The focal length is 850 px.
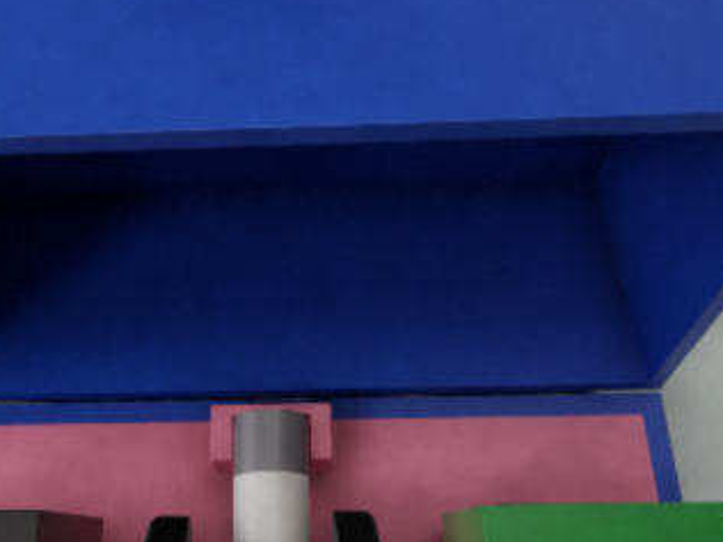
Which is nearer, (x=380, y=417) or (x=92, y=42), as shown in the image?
(x=92, y=42)

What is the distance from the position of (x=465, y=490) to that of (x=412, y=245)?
0.05 metres

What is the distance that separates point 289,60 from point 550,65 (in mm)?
29

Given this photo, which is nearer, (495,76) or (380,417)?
(495,76)

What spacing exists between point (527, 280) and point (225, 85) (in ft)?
0.28

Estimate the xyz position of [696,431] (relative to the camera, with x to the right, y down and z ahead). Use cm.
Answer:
(6.5, 3.1, 17.6)

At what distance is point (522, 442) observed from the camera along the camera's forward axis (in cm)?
15.2

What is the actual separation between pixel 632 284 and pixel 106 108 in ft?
0.34

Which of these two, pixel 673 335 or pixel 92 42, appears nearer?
pixel 92 42

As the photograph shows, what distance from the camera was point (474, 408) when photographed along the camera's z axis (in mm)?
154

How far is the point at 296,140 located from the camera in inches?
3.71

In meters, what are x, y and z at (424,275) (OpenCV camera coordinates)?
(0.011, 0.001, 0.164)

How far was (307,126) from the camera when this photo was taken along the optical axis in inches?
3.64

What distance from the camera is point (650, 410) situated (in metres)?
0.16

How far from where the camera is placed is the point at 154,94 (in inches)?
3.71

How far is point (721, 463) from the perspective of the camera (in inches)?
6.83

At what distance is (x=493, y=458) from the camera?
151 mm
